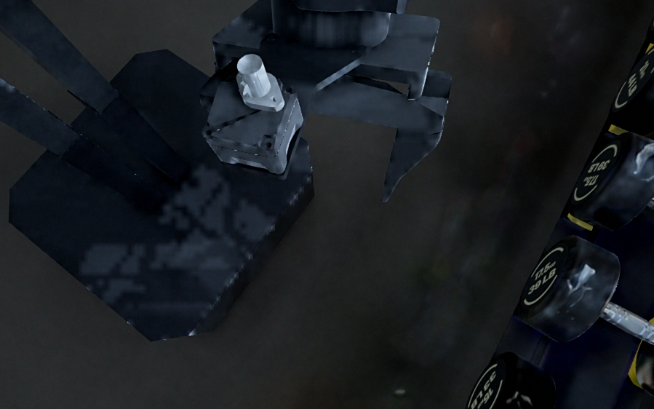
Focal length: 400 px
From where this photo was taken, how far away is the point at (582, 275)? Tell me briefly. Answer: The camera is 633 mm from the point at (582, 275).
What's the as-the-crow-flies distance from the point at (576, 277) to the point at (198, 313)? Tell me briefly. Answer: I'd say 747 mm.
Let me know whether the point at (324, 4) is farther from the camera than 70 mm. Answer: yes
